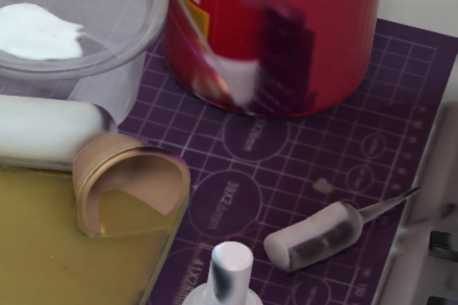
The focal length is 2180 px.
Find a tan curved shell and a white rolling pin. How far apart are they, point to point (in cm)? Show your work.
Tan curved shell: pixel (149, 163), depth: about 83.5 cm
White rolling pin: pixel (45, 142), depth: about 82.6 cm
Offset in the image plane: about 4.0 cm
Depth offset = 83.5 - 82.6 = 0.9 cm
Total distance = sqrt(offset in the image plane^2 + depth offset^2) = sqrt(4.0^2 + 0.9^2) = 4.1 cm
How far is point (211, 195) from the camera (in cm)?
85.6
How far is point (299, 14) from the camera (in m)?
0.850
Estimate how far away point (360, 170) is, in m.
0.871
